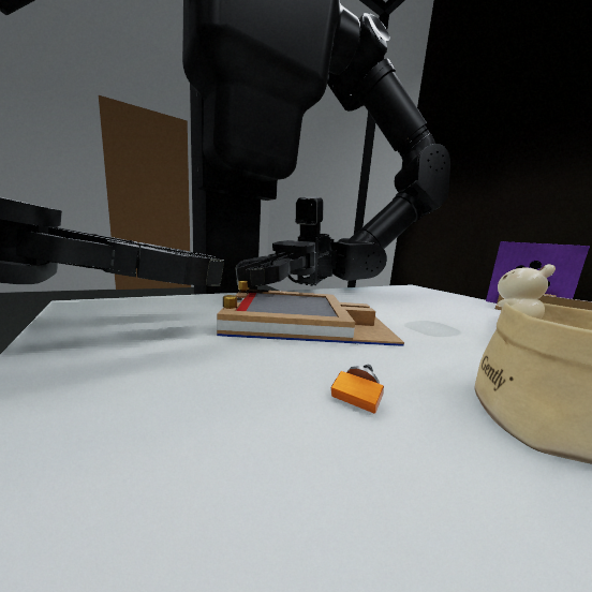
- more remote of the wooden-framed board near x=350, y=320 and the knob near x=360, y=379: the wooden-framed board
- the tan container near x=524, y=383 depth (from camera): 14.7 cm
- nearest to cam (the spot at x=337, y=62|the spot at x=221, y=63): the spot at x=221, y=63
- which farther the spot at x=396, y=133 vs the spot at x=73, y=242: the spot at x=396, y=133
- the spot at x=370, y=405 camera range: 16.4 cm
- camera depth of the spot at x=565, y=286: 46.9 cm
